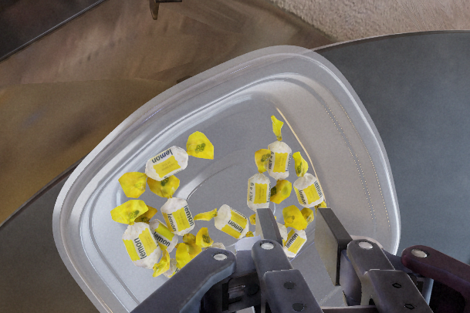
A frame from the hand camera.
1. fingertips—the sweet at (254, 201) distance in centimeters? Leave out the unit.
5.1
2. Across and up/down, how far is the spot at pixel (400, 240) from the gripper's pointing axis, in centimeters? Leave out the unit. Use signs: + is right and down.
11.3, 6.2
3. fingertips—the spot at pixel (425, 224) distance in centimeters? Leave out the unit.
17.5
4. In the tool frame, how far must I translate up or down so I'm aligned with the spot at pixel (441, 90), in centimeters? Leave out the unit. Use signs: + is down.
-6.1
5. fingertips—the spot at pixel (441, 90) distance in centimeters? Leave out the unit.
16.8
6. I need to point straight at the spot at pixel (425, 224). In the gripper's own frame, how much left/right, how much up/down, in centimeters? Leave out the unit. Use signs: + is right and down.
13.5, 5.0
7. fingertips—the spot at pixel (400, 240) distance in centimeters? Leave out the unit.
15.9
